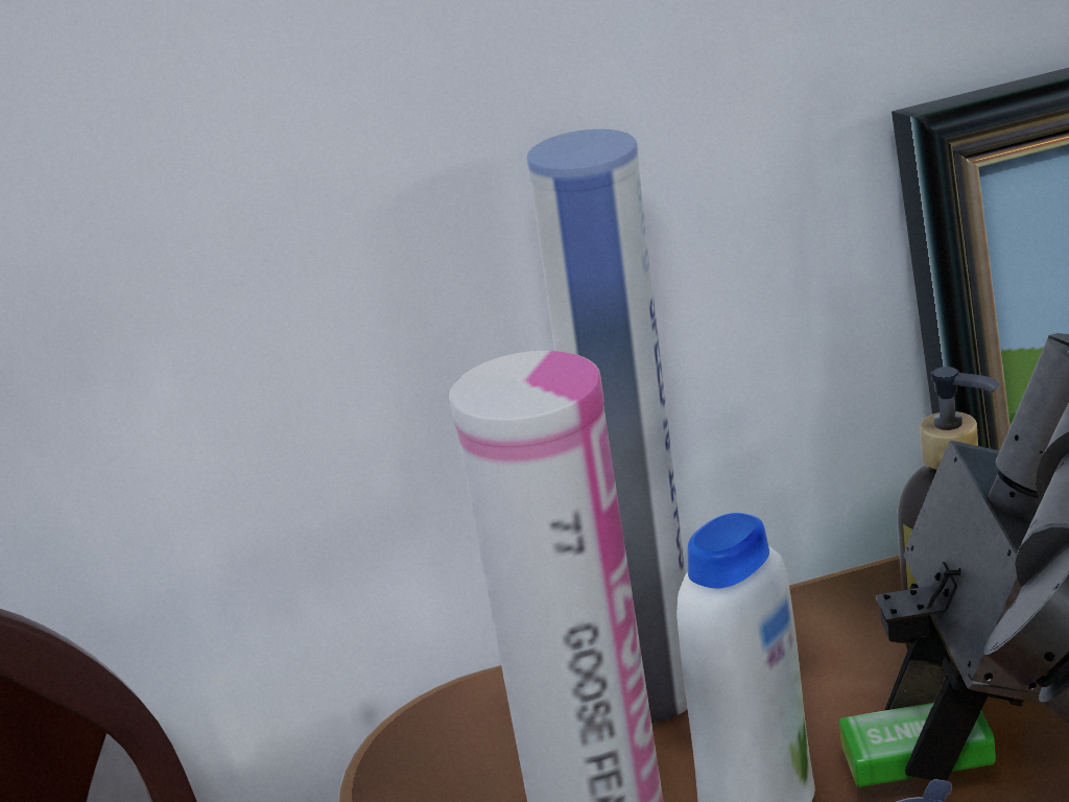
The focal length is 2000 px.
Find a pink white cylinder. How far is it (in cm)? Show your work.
Position in the image: (583, 674)
Edge pixels: (493, 625), (633, 604)
Size in the image = sqrt((633 - 493)^2 + (625 - 604)^2) = 142 px
Real size ≈ 7.0 cm
Distance = focal length * real size / size in the image = 2000 * 7.0 / 142 = 98.6 cm
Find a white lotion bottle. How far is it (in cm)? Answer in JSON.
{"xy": [742, 647], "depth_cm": 115.0}
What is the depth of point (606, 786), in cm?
101.0
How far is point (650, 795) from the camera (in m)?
1.03
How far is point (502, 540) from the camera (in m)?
0.95
